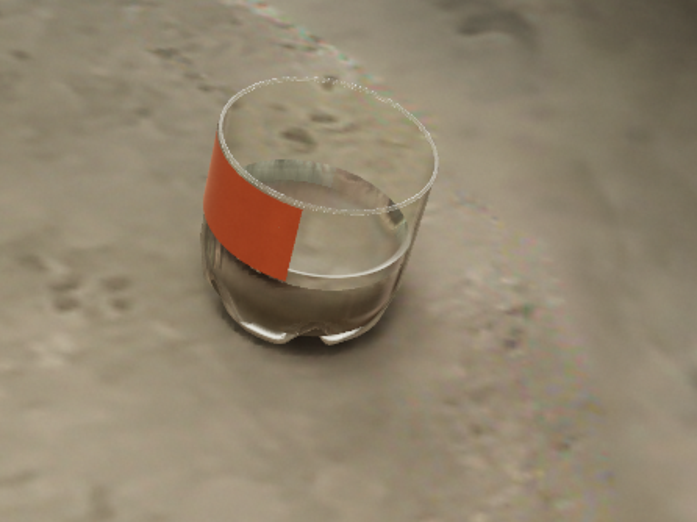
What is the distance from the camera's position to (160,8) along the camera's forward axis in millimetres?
679

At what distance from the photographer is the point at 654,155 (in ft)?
2.202

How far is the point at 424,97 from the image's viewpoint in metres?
0.670

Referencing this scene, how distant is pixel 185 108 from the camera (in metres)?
0.639

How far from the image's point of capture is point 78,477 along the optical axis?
51.0cm

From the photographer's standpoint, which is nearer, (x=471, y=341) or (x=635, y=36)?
(x=471, y=341)

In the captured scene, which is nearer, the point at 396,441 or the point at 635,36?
the point at 396,441

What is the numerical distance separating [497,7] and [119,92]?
0.154 metres

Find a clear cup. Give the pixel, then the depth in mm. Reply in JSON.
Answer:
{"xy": [347, 232], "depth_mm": 526}

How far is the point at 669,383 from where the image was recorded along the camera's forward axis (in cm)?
58.4

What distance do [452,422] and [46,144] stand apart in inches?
5.98

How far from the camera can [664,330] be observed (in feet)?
1.975

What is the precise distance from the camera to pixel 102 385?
21.14 inches

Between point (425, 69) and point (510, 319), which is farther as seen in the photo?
point (425, 69)

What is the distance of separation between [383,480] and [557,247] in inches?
4.80

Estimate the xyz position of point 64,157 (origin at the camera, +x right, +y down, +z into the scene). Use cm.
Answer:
(-8.3, -3.1, 60.8)

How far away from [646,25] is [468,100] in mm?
95

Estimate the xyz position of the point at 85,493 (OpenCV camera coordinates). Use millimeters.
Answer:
(-64, 57, 507)
